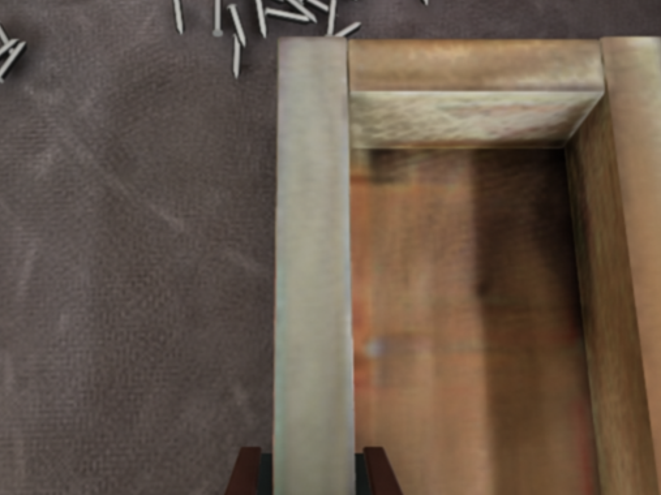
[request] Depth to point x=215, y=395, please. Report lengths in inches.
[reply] 8.0
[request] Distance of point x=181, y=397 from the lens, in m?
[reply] 0.203
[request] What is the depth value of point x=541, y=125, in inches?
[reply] 7.1
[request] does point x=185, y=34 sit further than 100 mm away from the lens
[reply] Yes
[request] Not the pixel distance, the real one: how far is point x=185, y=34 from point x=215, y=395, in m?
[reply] 0.107
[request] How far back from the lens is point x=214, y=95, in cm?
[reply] 22.9
